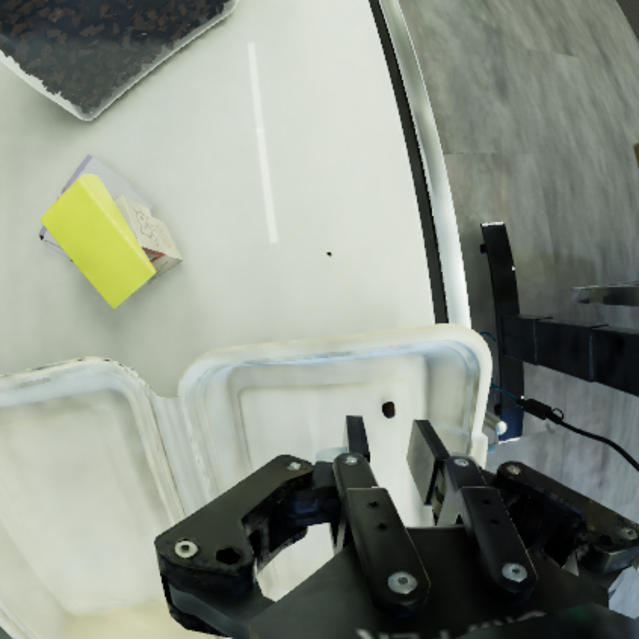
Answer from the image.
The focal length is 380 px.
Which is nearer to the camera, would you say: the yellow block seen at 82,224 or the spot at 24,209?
the yellow block seen at 82,224
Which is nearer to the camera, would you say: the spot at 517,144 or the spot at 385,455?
the spot at 385,455
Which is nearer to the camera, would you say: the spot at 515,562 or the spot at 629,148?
the spot at 515,562
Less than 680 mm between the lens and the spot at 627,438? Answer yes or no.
no
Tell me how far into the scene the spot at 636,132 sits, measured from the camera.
1034 mm
